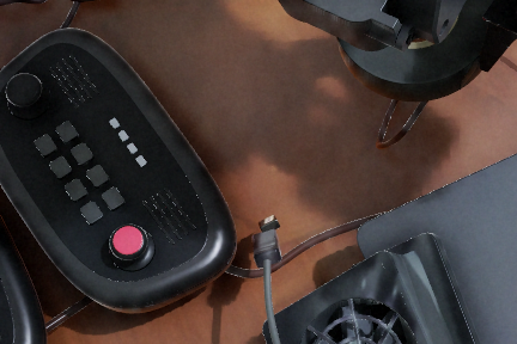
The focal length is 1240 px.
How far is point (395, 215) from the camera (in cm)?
56.5
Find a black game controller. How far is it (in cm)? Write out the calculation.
Pixel: (125, 232)
Edges: (28, 229), (175, 124)
Size in the image = √((175 − 28)² + (229 − 124)²) = 181 px
Actual size ≈ 8.6 cm
Depth = focal length × actual size ÷ size in the image = 1240 × 8.6 ÷ 181 = 58.9 cm
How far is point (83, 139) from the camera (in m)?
0.598
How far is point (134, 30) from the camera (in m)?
0.656
